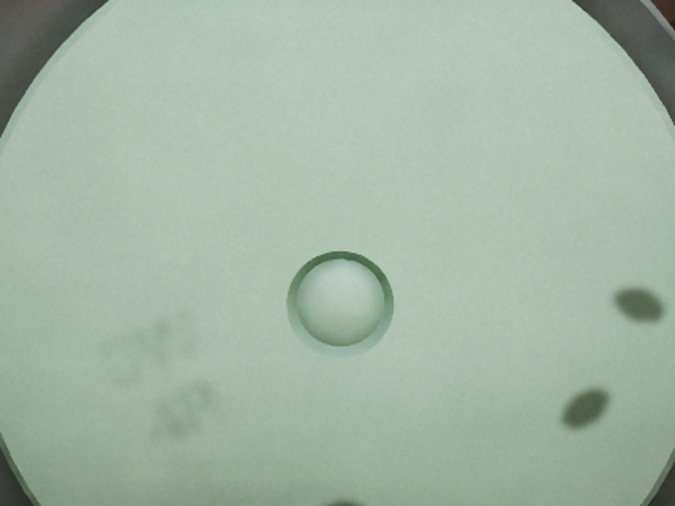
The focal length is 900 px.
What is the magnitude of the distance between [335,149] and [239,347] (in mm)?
15

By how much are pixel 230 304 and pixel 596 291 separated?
0.03 metres

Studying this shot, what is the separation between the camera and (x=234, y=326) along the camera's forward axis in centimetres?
6.1

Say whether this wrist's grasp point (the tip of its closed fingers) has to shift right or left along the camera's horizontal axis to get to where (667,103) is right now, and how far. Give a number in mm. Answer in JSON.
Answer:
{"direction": "right", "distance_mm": 22}

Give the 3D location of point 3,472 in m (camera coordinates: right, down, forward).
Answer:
(-0.023, 0.015, 0.064)

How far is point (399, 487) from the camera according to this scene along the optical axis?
0.06 meters

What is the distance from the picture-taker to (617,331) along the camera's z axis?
6.0cm

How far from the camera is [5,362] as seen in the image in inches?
2.40

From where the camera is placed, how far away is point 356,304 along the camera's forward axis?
0.06 metres

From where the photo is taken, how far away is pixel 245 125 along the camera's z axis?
6.0 cm

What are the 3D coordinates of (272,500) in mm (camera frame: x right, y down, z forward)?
(-4, 17, 61)

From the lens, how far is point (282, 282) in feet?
0.20

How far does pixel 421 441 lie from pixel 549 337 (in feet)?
0.04

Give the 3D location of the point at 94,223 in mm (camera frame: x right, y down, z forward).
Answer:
(-16, -2, 60)

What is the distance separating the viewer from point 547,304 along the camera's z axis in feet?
0.20

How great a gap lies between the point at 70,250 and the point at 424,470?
2.8 centimetres

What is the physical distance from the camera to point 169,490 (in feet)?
0.20

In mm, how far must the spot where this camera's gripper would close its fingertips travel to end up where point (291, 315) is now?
18

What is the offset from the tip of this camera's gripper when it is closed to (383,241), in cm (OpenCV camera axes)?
(0.3, -0.3, -1.9)

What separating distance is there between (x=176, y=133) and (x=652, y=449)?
0.04 metres

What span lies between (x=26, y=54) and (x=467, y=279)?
1.32 inches
